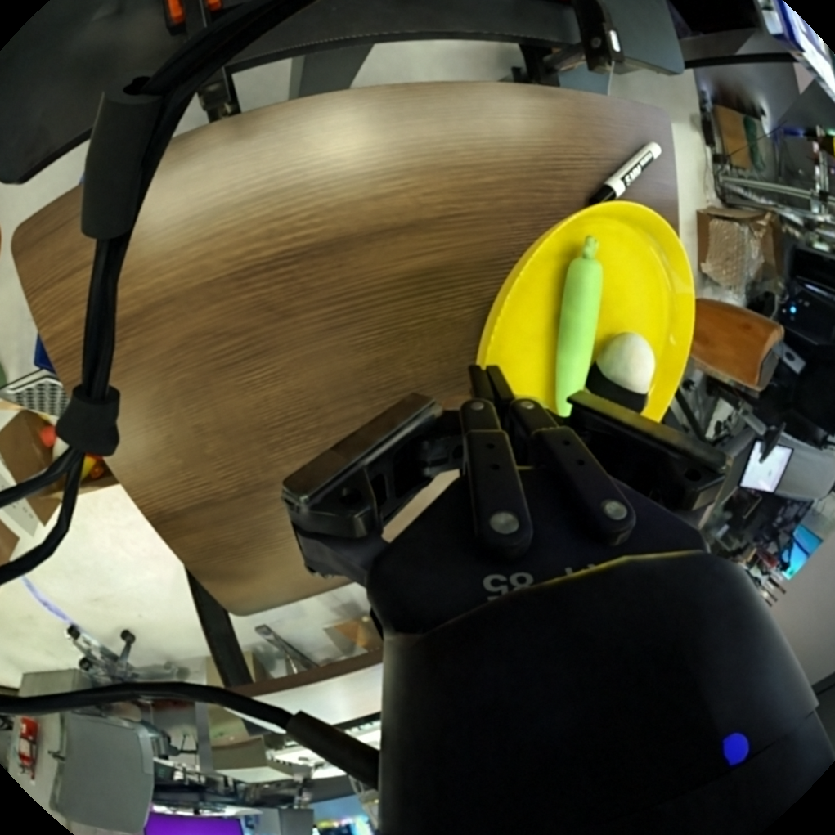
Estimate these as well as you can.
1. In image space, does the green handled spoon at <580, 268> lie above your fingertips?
yes
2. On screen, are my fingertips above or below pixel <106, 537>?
above
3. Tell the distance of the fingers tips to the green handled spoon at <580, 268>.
73 mm
